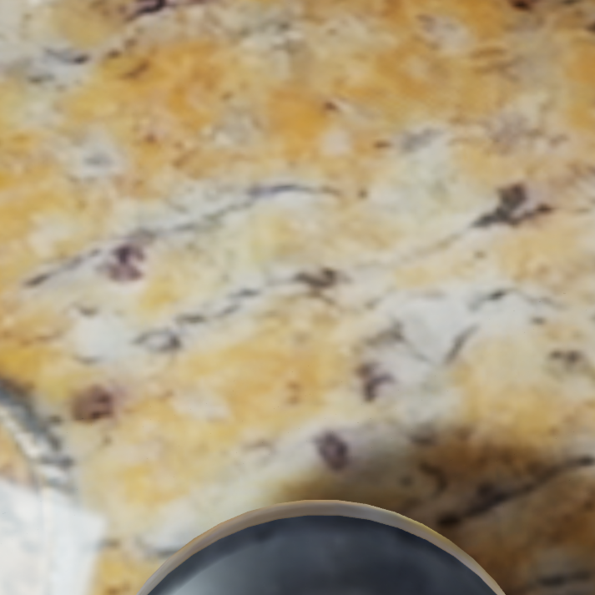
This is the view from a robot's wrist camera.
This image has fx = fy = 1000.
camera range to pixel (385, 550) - 10.3 centimetres
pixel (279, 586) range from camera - 10.3 centimetres
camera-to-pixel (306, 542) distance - 10.3 centimetres
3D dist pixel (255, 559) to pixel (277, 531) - 0.4 centimetres
